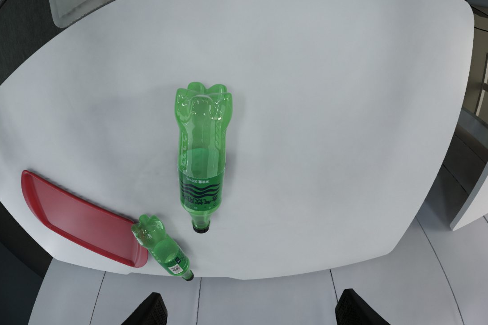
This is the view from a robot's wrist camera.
Between the green bottle located at column 199, row 177 and the red tray, which is further from where the shot was taken? Tell me briefly.
=> The red tray, by depth.
what's the real distance the red tray located at column 125, row 248 to the green bottle located at column 199, row 177
Tell me briefly.
=> I get 41.8 centimetres.
How wide is the green bottle located at column 199, row 177 where the fingers would close on it? Tell me briefly.
=> It's about 5.7 centimetres across.
